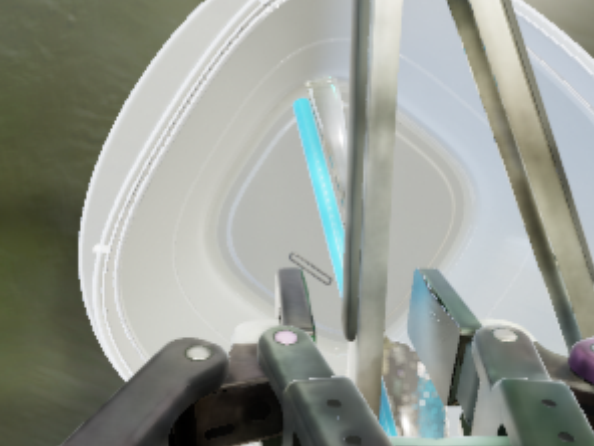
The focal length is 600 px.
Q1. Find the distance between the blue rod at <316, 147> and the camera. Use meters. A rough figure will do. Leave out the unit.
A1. 0.23

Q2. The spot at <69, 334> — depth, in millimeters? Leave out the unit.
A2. 258

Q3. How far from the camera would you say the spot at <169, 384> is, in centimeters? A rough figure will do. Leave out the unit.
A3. 11

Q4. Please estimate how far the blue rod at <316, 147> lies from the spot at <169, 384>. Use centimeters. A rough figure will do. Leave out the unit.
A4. 14

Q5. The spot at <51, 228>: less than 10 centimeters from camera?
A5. no

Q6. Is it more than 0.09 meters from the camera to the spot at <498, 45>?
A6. yes

